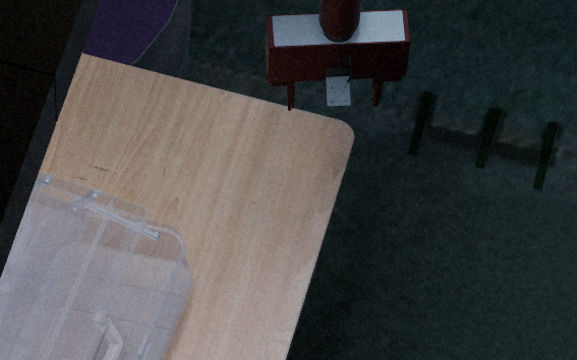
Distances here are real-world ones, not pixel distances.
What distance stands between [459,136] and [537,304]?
0.28 meters

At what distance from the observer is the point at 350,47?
4494 millimetres

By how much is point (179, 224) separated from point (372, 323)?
2.235 feet

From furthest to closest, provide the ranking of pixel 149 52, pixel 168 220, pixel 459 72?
pixel 459 72, pixel 149 52, pixel 168 220

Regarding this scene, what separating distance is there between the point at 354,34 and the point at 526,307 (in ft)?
3.10

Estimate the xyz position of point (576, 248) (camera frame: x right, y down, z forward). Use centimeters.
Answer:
(39.3, 9.4, 538.7)

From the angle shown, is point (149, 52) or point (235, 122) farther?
point (149, 52)

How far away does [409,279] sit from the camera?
535.7 centimetres

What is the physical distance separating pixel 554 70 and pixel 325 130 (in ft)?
2.71

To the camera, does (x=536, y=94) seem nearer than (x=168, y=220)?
No

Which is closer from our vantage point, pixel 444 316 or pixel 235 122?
pixel 235 122

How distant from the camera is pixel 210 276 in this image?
467.0 cm

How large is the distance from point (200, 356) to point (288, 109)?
0.31 meters

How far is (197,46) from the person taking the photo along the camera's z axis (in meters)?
5.53

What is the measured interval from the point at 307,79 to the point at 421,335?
84.3 cm

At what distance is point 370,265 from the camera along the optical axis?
5.37 meters

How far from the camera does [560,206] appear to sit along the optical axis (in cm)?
541.8

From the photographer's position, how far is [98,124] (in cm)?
476.5

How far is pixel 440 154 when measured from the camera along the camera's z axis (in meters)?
5.45

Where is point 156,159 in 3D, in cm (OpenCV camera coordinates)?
(-15.9, -2.5, 474.4)

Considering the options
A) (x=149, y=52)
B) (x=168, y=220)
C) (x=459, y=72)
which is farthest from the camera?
(x=459, y=72)

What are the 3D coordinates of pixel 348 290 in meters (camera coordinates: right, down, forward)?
(0.081, 0.150, 5.347)

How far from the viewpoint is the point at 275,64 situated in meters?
4.52
